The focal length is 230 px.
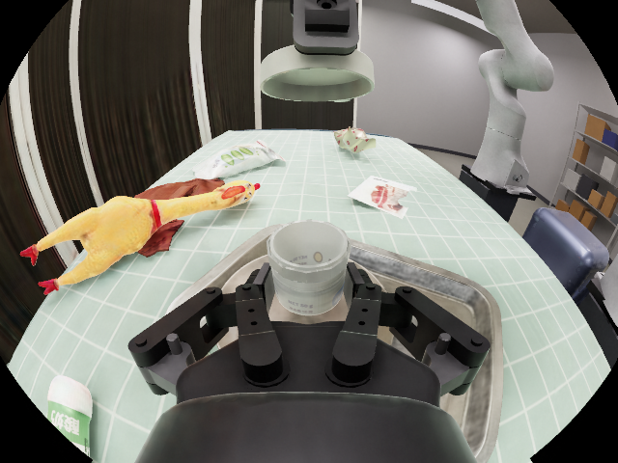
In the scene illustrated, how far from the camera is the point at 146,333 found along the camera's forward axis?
0.223ft

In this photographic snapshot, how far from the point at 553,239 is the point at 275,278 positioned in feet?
1.832

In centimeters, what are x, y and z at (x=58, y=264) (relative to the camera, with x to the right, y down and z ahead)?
(-48.7, 6.5, 25.1)

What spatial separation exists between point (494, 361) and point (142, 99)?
105.5cm

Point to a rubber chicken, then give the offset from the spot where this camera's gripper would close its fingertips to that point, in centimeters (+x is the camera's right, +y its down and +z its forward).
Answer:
(131, 224), offset (-19.2, -4.0, 4.3)

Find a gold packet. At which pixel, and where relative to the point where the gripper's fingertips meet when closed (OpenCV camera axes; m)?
[359, 140], offset (0.121, -0.249, 0.355)

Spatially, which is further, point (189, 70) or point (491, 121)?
point (189, 70)

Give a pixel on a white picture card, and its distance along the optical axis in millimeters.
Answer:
(375,192), 363 millimeters

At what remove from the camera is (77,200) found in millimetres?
406

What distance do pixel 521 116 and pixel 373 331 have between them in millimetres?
661

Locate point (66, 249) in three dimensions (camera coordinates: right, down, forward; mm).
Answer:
(-480, 35, 271)

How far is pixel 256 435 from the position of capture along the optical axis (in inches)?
0.78

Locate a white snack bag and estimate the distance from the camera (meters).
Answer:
(246, 156), 0.427 meters

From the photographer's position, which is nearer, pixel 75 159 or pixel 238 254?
pixel 238 254

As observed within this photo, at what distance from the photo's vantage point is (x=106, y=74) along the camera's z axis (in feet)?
1.454

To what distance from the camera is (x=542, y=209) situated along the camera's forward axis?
330mm

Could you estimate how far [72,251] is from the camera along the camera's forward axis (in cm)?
29.6

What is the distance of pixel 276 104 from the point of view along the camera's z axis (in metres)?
1.175

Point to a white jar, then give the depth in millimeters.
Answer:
(315, 282), 122 millimeters

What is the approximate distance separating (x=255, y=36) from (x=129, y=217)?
1291 millimetres

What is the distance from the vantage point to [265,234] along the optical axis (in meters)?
0.237

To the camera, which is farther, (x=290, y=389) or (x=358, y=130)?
(x=358, y=130)
